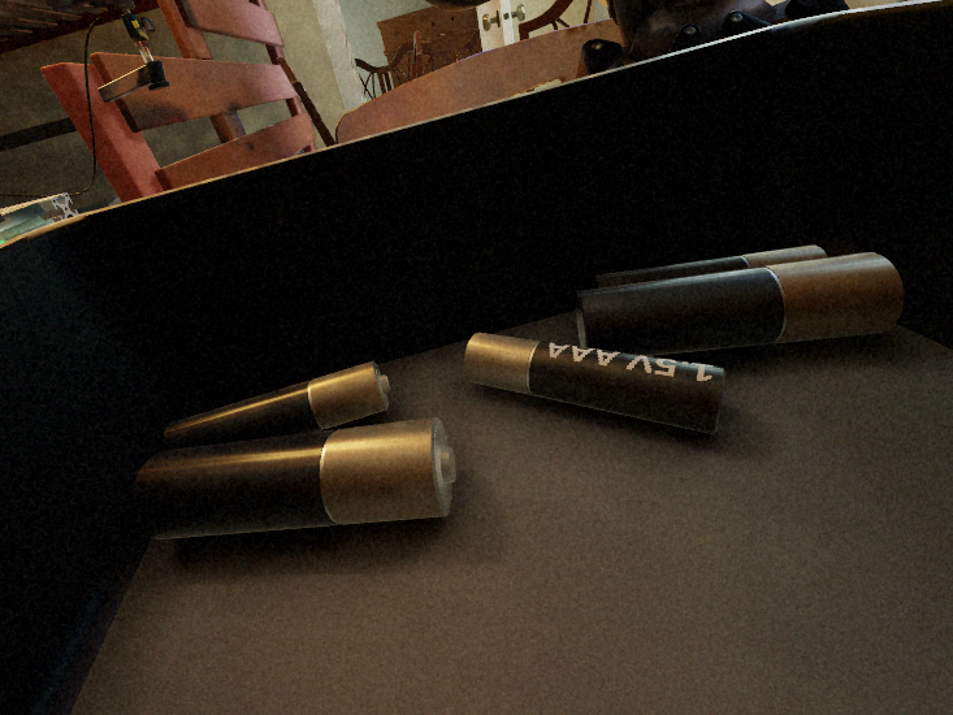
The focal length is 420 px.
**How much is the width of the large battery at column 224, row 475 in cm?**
1.3 cm

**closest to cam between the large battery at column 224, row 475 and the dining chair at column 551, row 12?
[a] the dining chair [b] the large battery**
b

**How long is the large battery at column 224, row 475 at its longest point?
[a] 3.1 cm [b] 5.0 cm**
b

